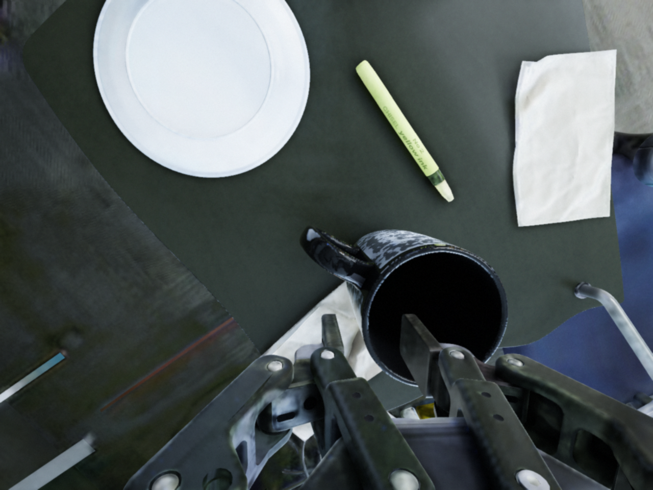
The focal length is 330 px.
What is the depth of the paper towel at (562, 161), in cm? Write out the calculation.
Physical span ≈ 16.4 cm
Endpoints: (561, 222), (566, 53)
Span in the image = √((566 − 561)² + (222 − 53)²) = 169 px
Distance = focal length × physical span / span in the image = 330 × 16.4 / 169 = 32.0 cm
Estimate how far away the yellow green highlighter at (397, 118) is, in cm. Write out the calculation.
Physical span ≈ 12.2 cm
Endpoints: (360, 63), (433, 173)
Span in the image = √((433 − 360)² + (173 − 63)²) = 132 px
Distance = focal length × physical span / span in the image = 330 × 12.2 / 132 = 30.5 cm
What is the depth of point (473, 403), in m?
0.087
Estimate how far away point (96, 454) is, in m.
1.116
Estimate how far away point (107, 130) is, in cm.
30.5
